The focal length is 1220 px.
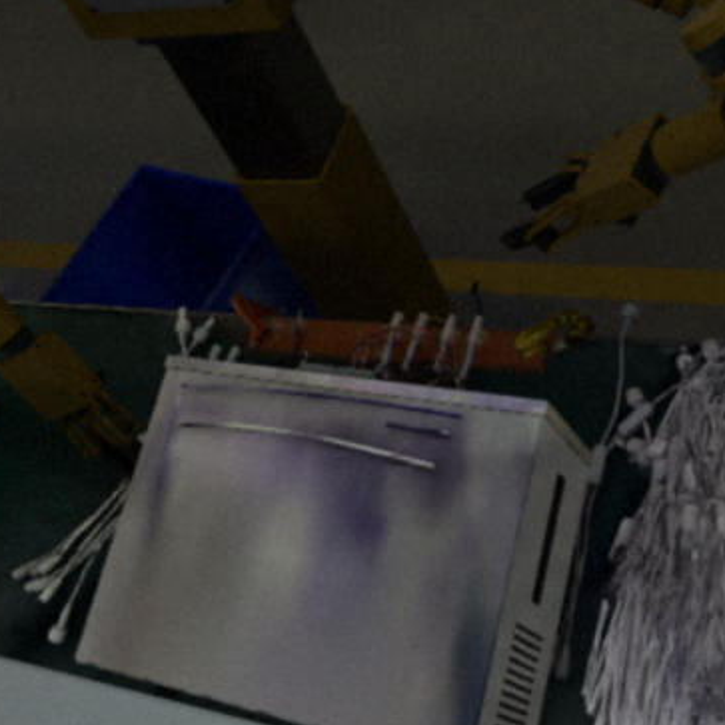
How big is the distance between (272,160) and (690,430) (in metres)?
0.776

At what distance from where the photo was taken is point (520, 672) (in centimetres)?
113.9

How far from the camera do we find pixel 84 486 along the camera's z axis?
63.70 inches

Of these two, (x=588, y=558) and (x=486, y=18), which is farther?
(x=486, y=18)

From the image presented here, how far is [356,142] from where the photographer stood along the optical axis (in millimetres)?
1859

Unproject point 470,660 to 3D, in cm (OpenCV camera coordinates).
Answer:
(9.4, 25.8, 107.6)

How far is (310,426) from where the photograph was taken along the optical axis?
1.227 meters

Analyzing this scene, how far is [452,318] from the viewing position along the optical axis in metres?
1.533

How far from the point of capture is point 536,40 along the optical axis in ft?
9.578

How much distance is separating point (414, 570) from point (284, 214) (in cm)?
87.2

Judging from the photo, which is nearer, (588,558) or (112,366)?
(588,558)

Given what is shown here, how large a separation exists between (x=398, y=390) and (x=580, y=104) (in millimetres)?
1725

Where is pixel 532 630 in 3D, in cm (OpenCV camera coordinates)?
(15.9, 25.0, 115.8)

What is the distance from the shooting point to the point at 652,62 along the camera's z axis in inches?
107.85

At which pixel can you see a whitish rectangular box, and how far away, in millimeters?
(316,614), 1151 millimeters

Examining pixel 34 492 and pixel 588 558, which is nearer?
pixel 588 558

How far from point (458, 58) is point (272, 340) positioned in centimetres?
156.8

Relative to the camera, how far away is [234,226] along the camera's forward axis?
2.575m
